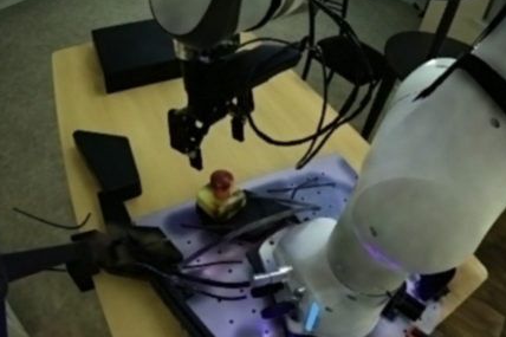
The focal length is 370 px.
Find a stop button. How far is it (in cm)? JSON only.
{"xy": [208, 202], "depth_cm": 61.1}
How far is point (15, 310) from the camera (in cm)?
118.4
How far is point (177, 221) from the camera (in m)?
0.629
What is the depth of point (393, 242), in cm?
22.7
